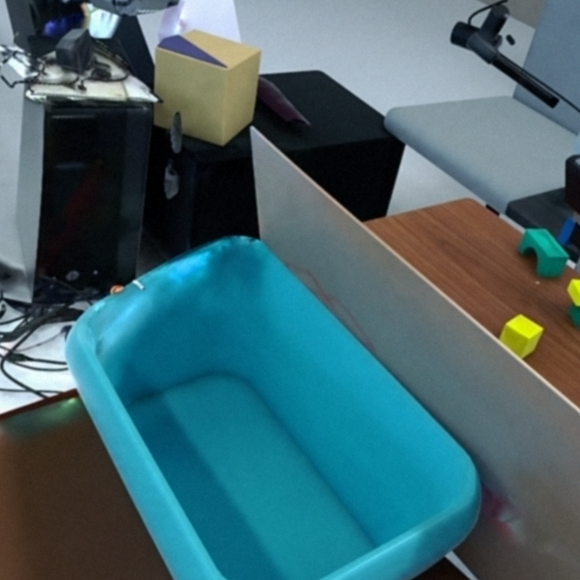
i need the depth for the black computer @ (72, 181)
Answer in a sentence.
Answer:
The distance from the camera to the black computer @ (72, 181) comes out to 1662 millimetres.
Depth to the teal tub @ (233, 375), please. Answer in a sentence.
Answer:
The distance from the camera to the teal tub @ (233, 375) comes out to 848 millimetres.
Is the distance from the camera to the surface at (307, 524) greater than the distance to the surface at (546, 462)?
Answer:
Yes
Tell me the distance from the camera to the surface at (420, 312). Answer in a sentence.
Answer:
Seen from the camera, the surface at (420, 312) lies at a depth of 554 millimetres.
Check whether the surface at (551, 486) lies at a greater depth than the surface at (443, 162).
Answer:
No
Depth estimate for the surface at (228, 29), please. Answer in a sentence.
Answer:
The range from the camera to the surface at (228, 29) is 1936 millimetres.
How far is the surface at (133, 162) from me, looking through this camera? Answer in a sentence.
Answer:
Relative to the camera, the surface at (133, 162) sits at a depth of 1684 millimetres.
